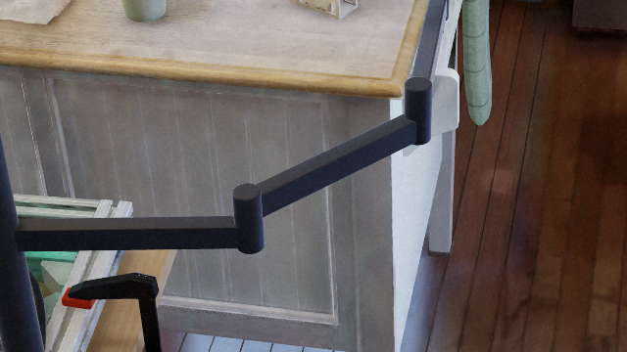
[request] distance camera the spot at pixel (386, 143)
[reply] 1.26 m.
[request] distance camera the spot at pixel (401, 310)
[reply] 2.24 m.
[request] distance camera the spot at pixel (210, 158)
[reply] 2.06 m.
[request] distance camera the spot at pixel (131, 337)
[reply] 1.60 m.
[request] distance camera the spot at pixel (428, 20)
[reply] 1.38 m.
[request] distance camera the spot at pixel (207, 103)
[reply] 2.01 m.
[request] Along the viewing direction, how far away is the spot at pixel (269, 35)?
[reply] 1.99 m.
